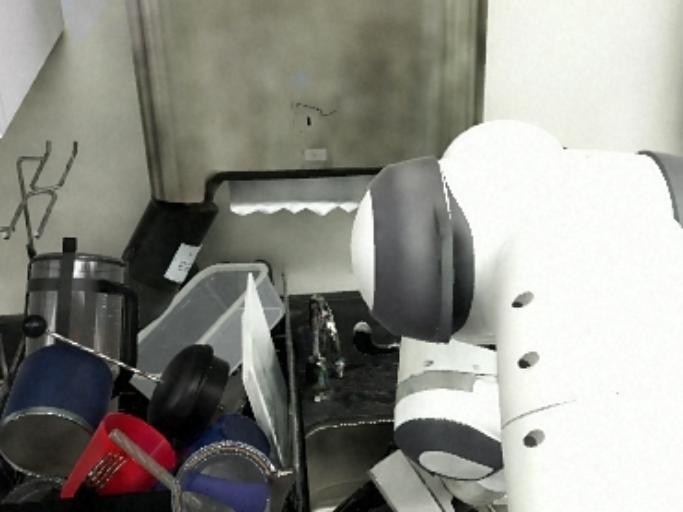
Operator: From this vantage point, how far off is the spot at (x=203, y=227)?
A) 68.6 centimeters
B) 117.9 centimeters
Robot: B) 117.9 centimeters
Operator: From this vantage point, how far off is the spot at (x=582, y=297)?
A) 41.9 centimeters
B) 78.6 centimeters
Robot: A) 41.9 centimeters
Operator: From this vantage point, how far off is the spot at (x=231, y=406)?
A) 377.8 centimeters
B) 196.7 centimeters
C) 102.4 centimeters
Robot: C) 102.4 centimeters
